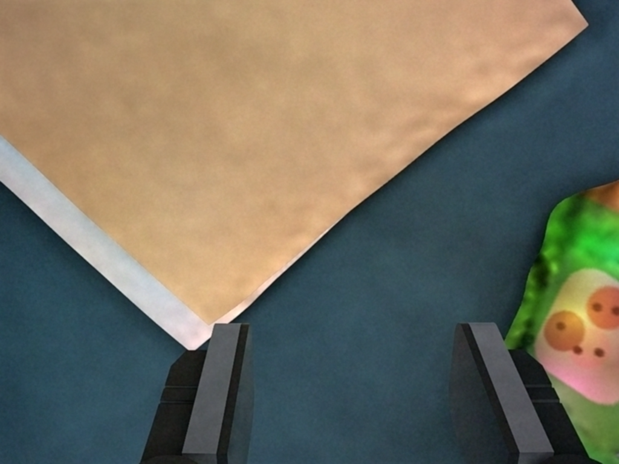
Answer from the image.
* **the spot at pixel (255,264) depth estimate:** 216 mm.
* **the spot at pixel (280,91)–the spot at pixel (486,411) distance:** 112 mm.
* **distance from camera to the spot at pixel (486,411):** 115 mm.
* **the spot at pixel (158,237) distance from lens:** 214 mm.
